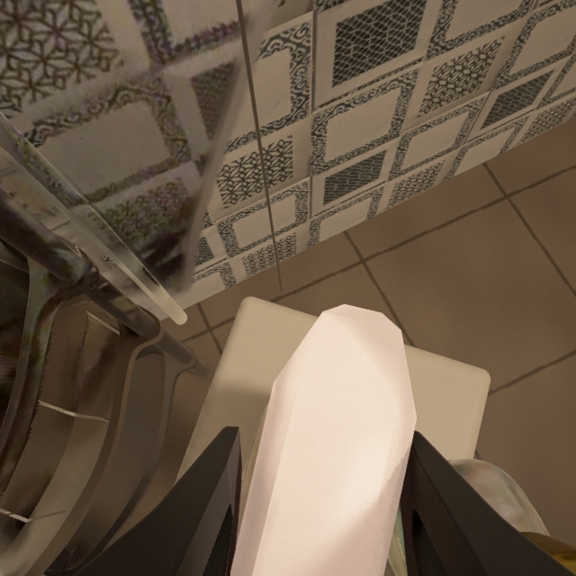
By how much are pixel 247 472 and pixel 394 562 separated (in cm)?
20.0

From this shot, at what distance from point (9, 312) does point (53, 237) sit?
0.082 m

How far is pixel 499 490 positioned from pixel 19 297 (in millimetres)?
359

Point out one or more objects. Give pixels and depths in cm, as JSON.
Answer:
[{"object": "pipe", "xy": [78, 212], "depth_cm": 51.0}]

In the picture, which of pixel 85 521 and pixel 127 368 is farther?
pixel 85 521

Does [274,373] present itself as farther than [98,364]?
No

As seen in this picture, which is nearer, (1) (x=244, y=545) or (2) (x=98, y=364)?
(1) (x=244, y=545)

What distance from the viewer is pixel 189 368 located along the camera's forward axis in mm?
804

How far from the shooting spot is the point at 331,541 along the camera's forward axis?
0.092 m

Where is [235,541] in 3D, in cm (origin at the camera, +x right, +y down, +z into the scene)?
(-1.0, 4.9, 10.5)

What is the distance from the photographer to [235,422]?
0.386 m

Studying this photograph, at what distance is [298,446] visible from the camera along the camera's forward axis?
0.096 metres

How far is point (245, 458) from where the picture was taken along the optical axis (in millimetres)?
378

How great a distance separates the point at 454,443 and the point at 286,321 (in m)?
0.147

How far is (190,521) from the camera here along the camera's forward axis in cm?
7.4

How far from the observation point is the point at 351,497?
0.307ft

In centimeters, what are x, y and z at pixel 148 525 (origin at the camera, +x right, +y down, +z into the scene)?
(-1.9, 3.2, 7.3)

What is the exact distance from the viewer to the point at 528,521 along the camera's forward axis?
190 mm
